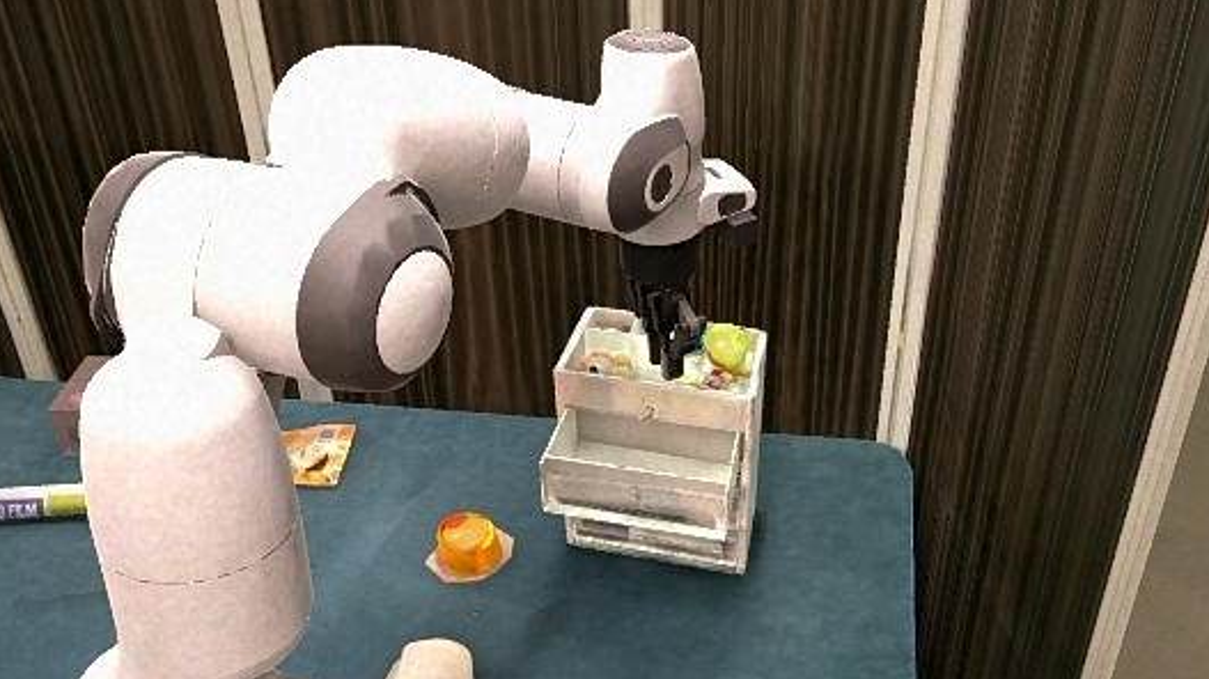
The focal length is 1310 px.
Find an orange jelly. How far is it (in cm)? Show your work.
Position in the image: (457, 549)
Opposite edges: (440, 576), (493, 524)
Size in pixels = sqrt((493 - 440)**2 + (576 - 524)**2) = 74 px
Actual size ~ 8.3 cm
Distance from the camera = focal length * actual size / size in pixels = 1310 * 8.3 / 74 = 146.9 cm
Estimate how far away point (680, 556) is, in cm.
147.3
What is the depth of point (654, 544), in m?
1.487
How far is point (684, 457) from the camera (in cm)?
141.5
